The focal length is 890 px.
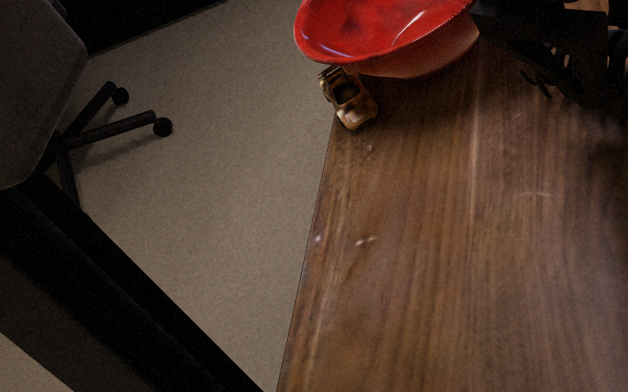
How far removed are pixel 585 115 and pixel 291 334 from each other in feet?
0.69

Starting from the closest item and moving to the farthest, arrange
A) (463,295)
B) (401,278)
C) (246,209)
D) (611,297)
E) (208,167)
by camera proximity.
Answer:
(611,297) < (463,295) < (401,278) < (246,209) < (208,167)

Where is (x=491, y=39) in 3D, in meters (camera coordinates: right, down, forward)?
(0.092, -0.081, 0.462)

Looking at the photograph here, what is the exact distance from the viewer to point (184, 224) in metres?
2.25

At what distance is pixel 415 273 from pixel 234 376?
1.933 feet

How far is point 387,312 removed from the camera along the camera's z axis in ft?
1.59

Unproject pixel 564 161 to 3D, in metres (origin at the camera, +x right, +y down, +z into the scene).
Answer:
(0.139, -0.019, 0.494)

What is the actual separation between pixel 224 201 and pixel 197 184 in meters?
0.15

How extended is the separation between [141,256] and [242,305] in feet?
1.43

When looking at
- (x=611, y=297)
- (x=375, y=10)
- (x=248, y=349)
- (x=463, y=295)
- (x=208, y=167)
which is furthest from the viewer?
(x=208, y=167)

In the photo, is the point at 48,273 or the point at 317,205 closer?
the point at 317,205

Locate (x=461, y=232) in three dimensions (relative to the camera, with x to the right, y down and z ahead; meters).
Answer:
(0.083, 0.020, 0.497)

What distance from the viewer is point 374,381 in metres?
0.46

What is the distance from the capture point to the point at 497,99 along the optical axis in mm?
560

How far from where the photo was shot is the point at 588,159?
486mm

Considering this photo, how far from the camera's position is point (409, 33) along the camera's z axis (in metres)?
0.65

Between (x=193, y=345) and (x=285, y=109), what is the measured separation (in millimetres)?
1432

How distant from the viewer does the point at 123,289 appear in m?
0.93

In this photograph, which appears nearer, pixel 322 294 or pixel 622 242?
pixel 622 242

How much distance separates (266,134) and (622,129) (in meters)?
1.88

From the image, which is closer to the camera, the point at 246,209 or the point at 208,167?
the point at 246,209

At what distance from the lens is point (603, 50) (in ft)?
1.43

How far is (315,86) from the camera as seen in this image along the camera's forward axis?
2378 millimetres
